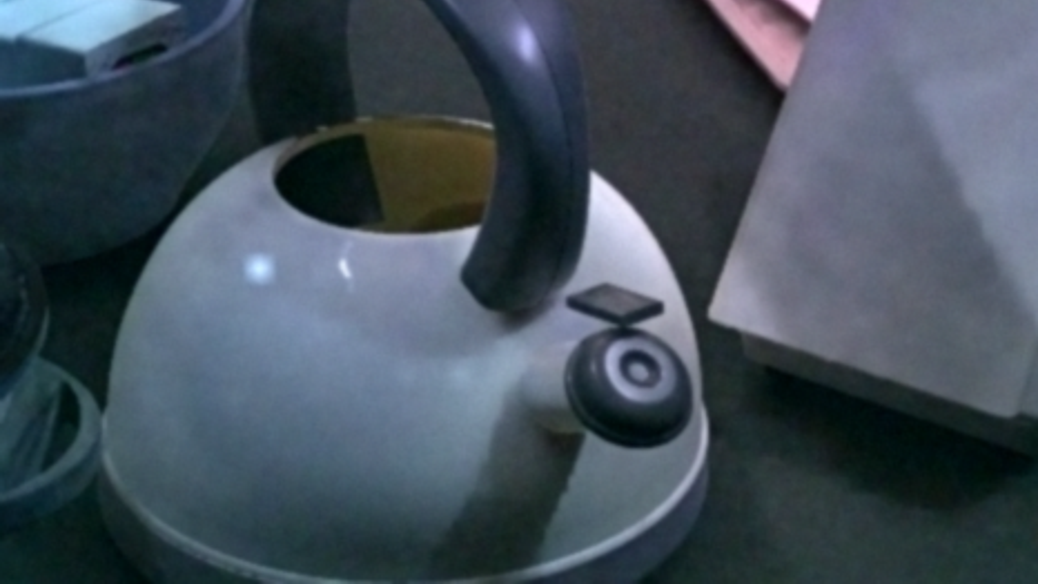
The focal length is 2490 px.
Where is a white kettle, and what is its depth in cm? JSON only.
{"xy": [535, 384], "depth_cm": 45.9}
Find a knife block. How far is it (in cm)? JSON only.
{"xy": [958, 166], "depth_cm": 53.0}
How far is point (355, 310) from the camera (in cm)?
46.2
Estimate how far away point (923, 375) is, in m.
0.52
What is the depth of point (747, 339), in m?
0.56
